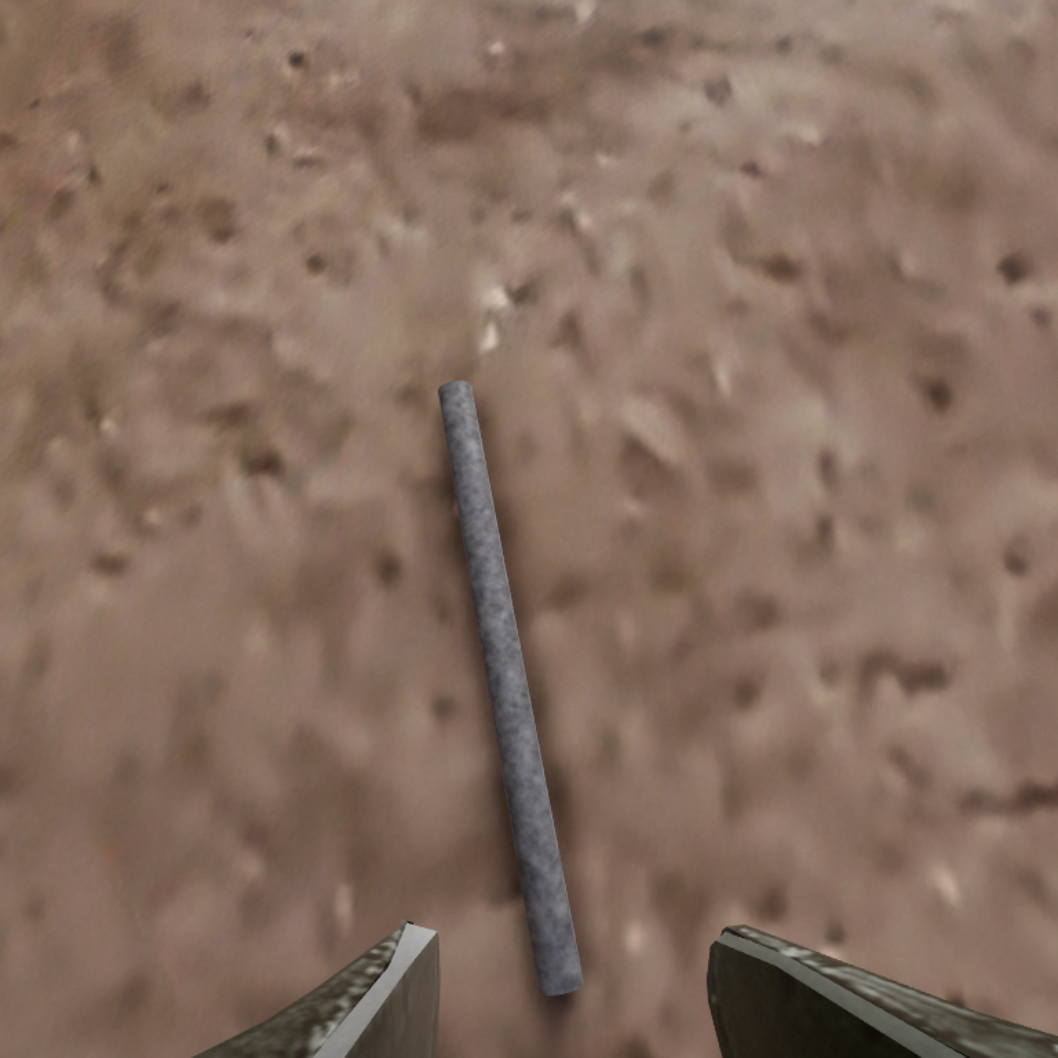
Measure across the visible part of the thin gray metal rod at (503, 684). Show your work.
Real size ≈ 15.1 cm
Edges: (447, 382), (562, 994)
Size in pixels = √((562 - 447)² + (994 - 382)²) = 623 px
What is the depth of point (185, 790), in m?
0.151
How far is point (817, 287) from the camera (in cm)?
19.7
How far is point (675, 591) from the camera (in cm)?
16.6
